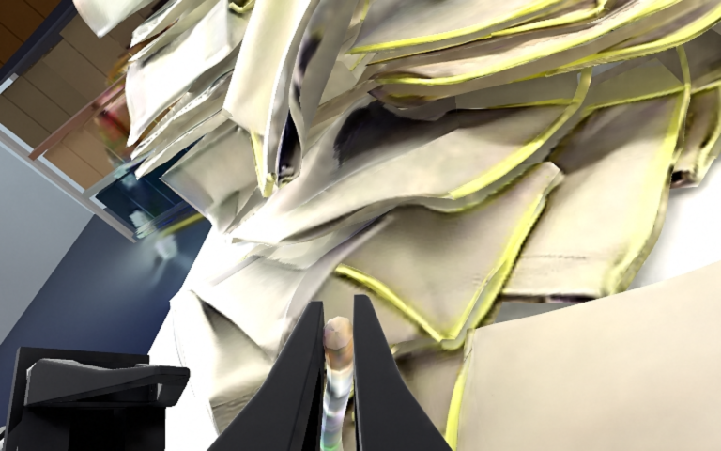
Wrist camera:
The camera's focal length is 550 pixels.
From the viewpoint of this photo, the spot at (558,316) is 38 centimetres away.
The actual distance between the spot at (660,182) and the spot at (299,393) is close to 38 centimetres.
Looking through the camera, the spot at (704,162) is about 41 centimetres away.
Of the spot at (423,393) and the spot at (299,393), the shallower in depth is the spot at (299,393).
The spot at (531,201) has a depth from the camera of 44 centimetres.
The camera sees the spot at (399,45) at a depth of 45 centimetres.
